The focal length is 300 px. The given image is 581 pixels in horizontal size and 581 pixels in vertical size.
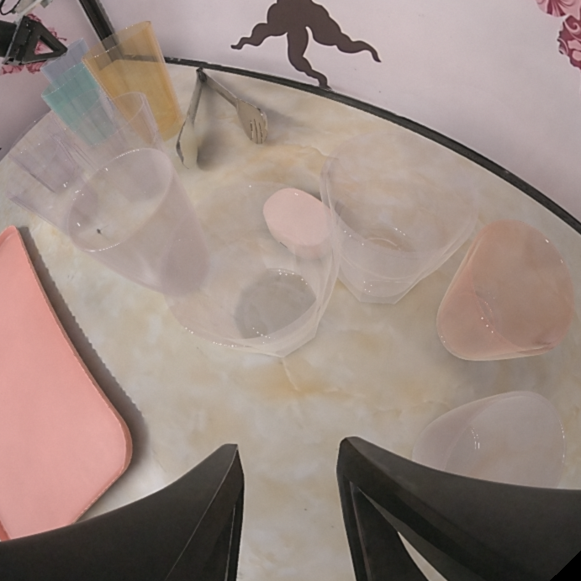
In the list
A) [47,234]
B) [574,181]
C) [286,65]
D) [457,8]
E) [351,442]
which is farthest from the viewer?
[286,65]

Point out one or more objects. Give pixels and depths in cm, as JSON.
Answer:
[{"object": "peach glass", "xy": [489, 313], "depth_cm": 18.0}, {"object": "pink tray", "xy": [26, 429], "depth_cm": 18.6}, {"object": "clear glass", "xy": [219, 269], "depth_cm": 17.9}]

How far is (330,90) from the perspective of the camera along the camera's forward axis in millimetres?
328

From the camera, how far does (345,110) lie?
0.942 feet

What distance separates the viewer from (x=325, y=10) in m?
0.236

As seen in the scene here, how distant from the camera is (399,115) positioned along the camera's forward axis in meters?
0.298

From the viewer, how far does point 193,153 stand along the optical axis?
0.278m

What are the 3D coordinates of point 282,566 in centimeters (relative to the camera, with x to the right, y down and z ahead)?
(0.0, 19.1, 14.3)

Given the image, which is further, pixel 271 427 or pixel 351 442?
pixel 271 427

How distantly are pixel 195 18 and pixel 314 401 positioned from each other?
1.889 feet

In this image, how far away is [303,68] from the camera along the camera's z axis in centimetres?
32.5

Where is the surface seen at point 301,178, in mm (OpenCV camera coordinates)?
(11, -100, 255)

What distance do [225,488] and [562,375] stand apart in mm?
259

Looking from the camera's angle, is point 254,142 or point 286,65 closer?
point 254,142

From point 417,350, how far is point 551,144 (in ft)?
0.865

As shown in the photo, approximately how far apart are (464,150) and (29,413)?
0.531 meters

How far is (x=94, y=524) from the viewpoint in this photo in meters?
0.022

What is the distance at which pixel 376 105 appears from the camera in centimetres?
30.8
